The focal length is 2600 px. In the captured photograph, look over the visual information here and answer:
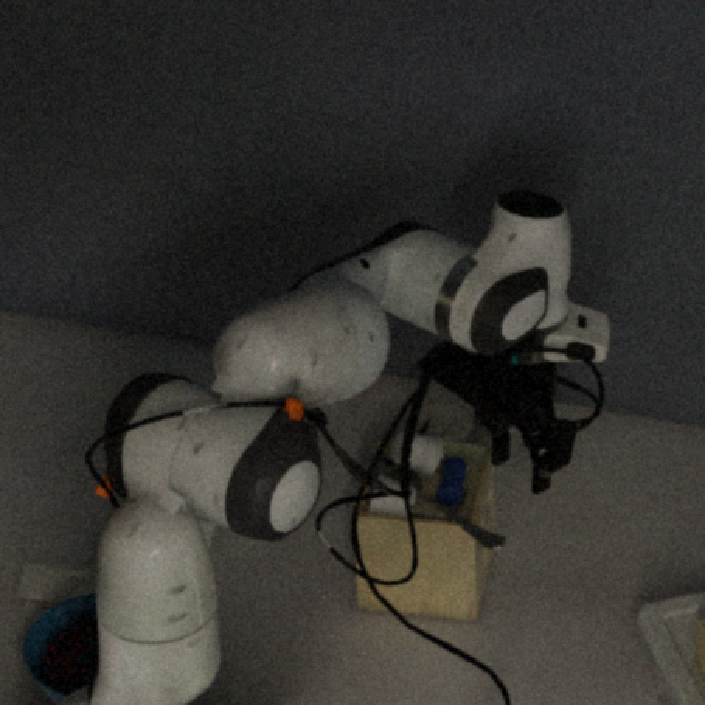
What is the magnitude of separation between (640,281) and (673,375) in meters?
0.141

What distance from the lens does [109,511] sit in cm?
319.1

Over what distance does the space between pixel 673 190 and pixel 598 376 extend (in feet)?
1.709

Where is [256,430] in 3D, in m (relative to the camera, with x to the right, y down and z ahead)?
(-0.085, 0.069, 2.299)

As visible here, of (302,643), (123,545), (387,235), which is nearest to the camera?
(123,545)

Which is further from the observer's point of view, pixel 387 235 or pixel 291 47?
pixel 291 47

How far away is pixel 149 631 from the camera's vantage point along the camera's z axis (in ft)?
7.618

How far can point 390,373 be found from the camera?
11.125 feet

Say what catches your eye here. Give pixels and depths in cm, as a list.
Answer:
- blue cylinder [448,479]: 297.0 cm
- blue bowl [59,615]: 295.9 cm

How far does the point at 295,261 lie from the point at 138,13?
38.4 centimetres

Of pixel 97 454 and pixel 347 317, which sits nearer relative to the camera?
pixel 347 317

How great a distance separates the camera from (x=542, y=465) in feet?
9.130

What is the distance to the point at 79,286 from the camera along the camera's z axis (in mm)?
3474

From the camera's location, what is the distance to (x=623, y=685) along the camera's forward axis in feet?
9.549

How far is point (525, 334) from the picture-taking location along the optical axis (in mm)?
2615

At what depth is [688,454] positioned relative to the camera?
323.7 centimetres

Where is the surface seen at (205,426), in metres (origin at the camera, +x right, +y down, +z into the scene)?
(-0.131, 0.066, 2.311)

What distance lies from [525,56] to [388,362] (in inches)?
20.34
